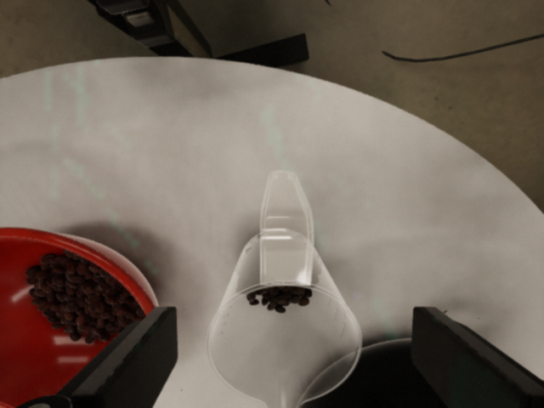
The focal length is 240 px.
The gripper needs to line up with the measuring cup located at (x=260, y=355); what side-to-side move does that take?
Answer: 1.6 centimetres left.
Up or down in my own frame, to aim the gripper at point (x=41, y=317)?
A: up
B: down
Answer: B: down
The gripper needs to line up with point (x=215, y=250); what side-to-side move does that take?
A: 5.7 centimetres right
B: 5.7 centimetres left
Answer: B: 5.7 centimetres left
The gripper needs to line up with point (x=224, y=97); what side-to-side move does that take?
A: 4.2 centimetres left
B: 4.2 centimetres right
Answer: A: 4.2 centimetres left
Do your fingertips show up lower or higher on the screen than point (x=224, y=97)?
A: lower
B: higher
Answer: A: lower
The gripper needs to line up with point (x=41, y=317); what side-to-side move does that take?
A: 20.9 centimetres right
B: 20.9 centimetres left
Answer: B: 20.9 centimetres left
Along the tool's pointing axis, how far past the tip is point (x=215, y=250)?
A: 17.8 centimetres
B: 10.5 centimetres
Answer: B: 10.5 centimetres
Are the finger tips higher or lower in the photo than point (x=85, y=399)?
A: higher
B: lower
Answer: A: higher
